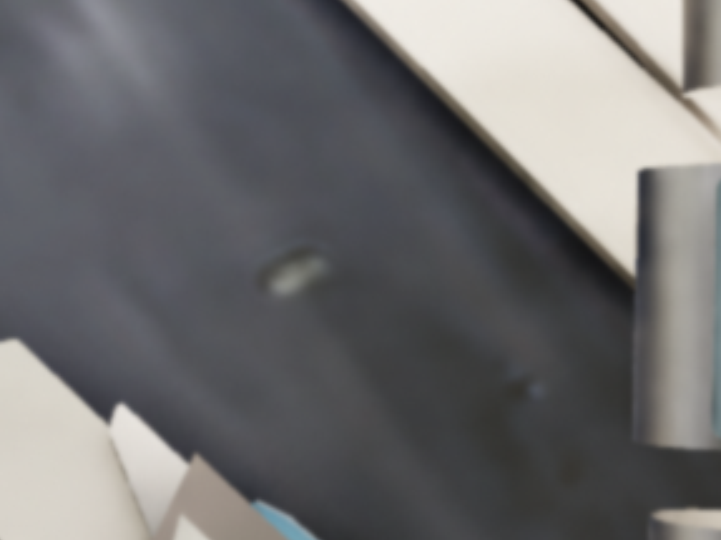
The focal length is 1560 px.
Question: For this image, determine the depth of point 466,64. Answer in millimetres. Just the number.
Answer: 219

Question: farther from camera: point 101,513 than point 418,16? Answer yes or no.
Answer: No

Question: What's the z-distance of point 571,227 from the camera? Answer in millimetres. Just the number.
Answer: 211

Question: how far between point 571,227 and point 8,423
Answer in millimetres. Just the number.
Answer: 81

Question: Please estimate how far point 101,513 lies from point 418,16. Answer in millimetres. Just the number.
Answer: 90

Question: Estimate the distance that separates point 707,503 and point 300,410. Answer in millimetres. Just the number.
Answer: 52

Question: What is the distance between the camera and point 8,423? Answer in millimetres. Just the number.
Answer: 171

